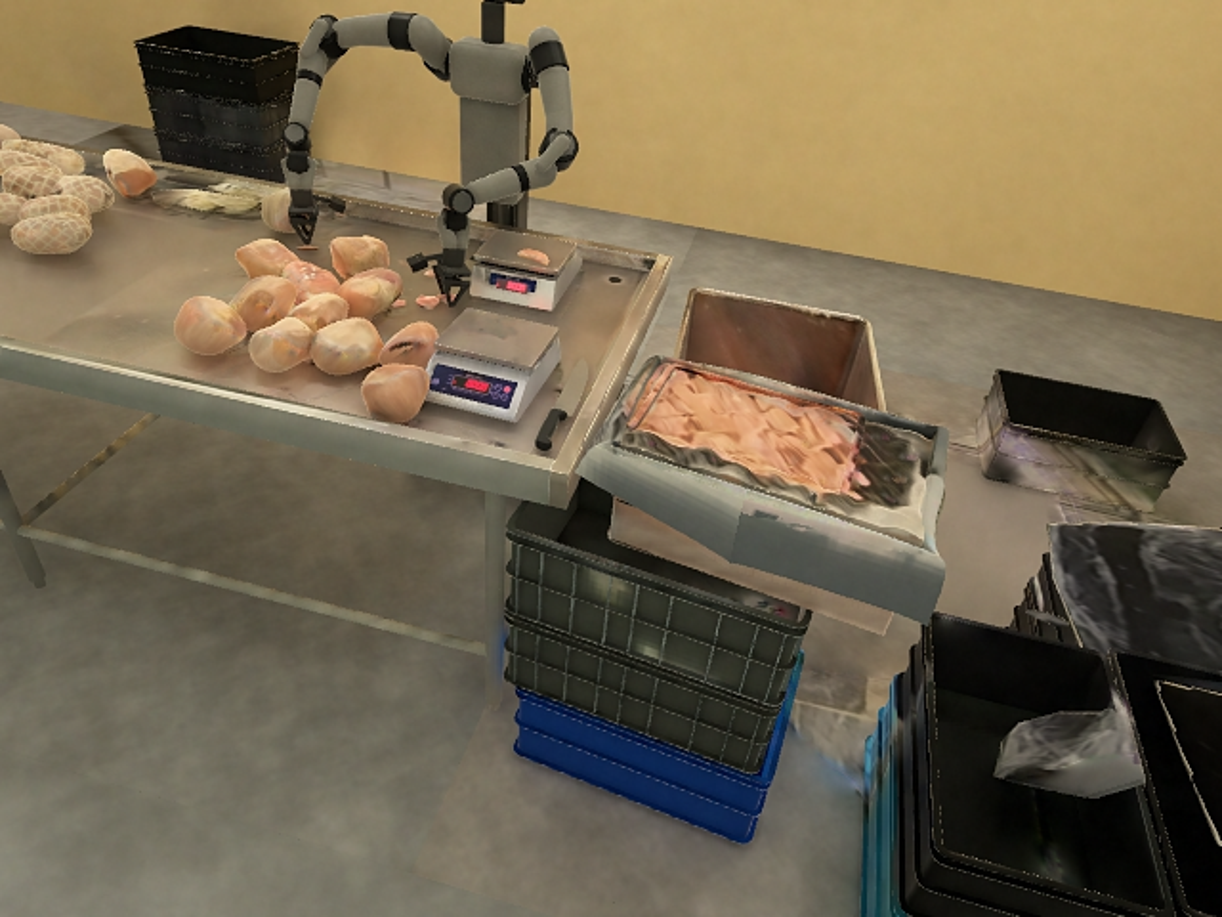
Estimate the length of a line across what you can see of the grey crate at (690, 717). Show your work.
Real size ≈ 58.7 cm
Edges: (504, 648), (769, 739)
Size in the image = √((769 - 504)² + (739 - 648)²) = 280 px
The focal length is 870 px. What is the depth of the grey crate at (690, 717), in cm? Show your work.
Depth = focal length · real size / size in the image = 870 · 58.7 / 280 = 182.4 cm
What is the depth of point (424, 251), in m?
2.416
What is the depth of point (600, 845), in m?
1.940
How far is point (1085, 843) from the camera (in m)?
1.748
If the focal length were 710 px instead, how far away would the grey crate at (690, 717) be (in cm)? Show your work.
Depth = focal length · real size / size in the image = 710 · 58.7 / 280 = 148.8 cm
